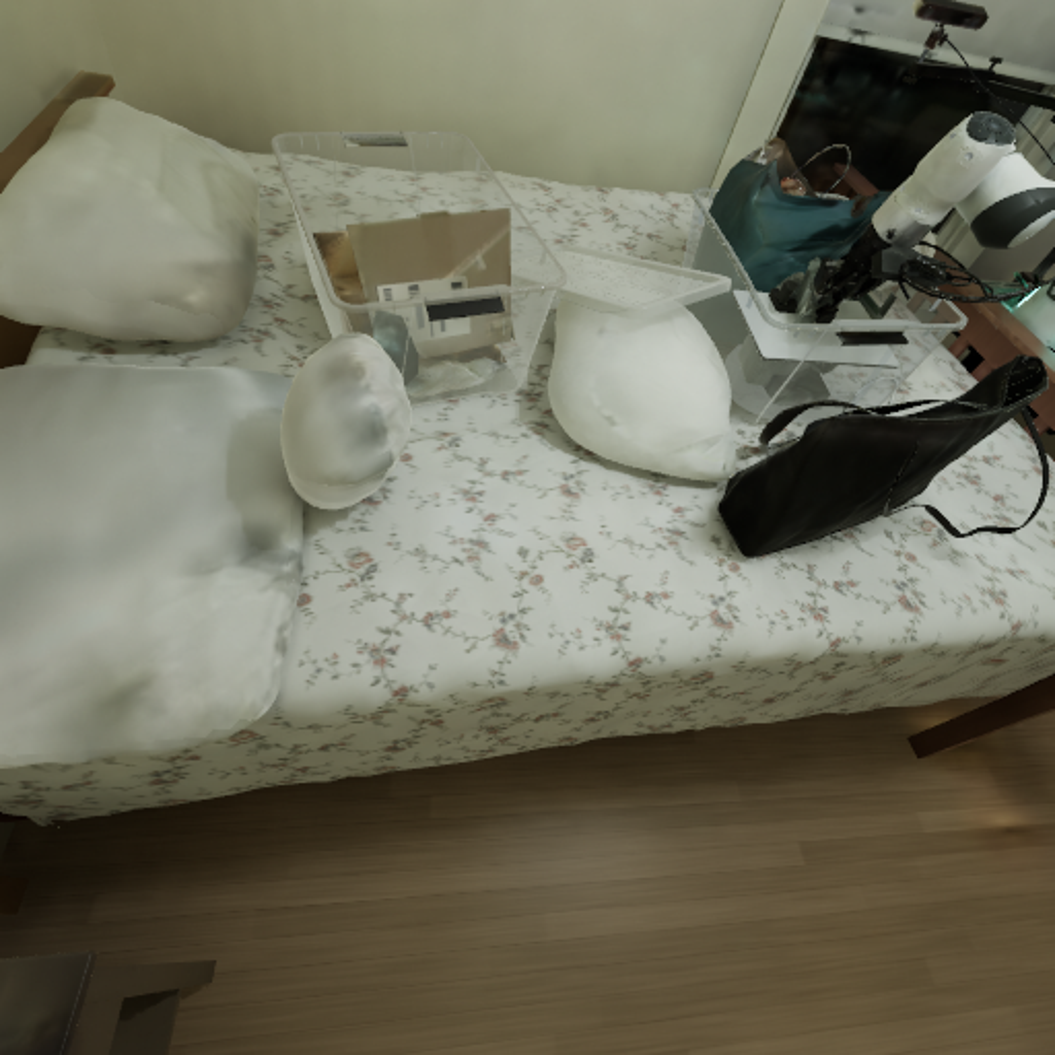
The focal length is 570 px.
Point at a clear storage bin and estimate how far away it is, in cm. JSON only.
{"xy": [439, 330], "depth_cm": 94.6}
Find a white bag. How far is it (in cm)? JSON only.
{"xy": [355, 376], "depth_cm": 70.2}
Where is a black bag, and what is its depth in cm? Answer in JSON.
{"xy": [870, 470], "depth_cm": 83.6}
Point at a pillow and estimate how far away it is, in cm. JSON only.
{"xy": [167, 192], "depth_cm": 104.3}
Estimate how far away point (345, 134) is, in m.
1.105
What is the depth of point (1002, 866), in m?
1.506
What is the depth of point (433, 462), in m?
0.982
